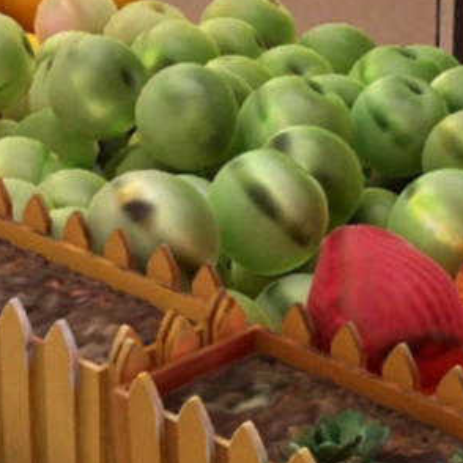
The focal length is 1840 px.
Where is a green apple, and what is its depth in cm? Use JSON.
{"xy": [268, 227], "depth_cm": 113.2}
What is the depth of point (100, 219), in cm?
109.5
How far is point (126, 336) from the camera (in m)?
0.95
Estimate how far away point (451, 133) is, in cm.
129.1
